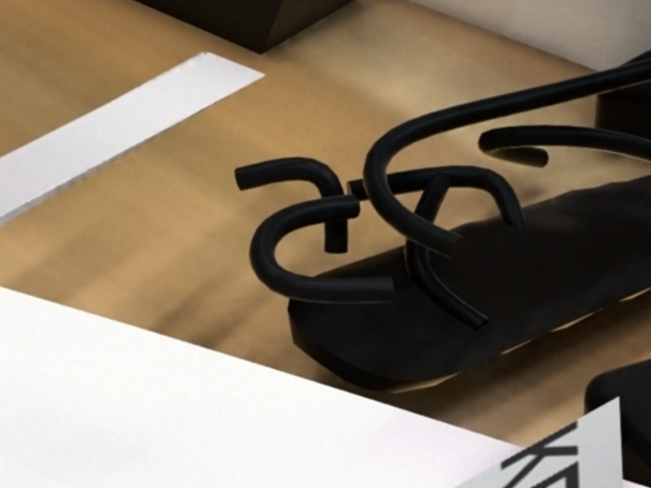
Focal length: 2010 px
(1) Is the spot at pixel <131, 85> or is the spot at pixel <79, 471> the farther one from the camera? Use a full sentence.
Solution: Depth comparison of the spot at pixel <131, 85> and the spot at pixel <79, 471>: the farther is the spot at pixel <131, 85>.
(2) Along the viewing direction, how far away is the spot at pixel <493, 263>? Use a full sentence.
Solution: Relative to the camera, the spot at pixel <493, 263> sits at a depth of 0.354 meters.
(3) Which is at less depth: the spot at pixel <391, 208> or the spot at pixel <449, 435>? Use a full sentence.
Solution: For the spot at pixel <391, 208> versus the spot at pixel <449, 435>, closer to the camera is the spot at pixel <449, 435>.
(4) How far do you reckon the spot at pixel <391, 208> is from the spot at pixel <131, 85>? Use a full sentence.
Solution: As the crow flies, the spot at pixel <391, 208> to the spot at pixel <131, 85> is 0.129 meters.
(5) Would you say the spot at pixel <40, 459> sits under 0.2 meters away from the camera? Yes or no?
Solution: no
(6) Estimate how far from the lens the spot at pixel <15, 259> is. Use a full sentence.
Solution: From the look of it, the spot at pixel <15, 259> is 0.400 meters from the camera.
(7) Give the 3D distance separating the spot at pixel <40, 459> and the spot at pixel <79, 471>. Use a full sentence.
Solution: As the crow flies, the spot at pixel <40, 459> to the spot at pixel <79, 471> is 0.006 meters.
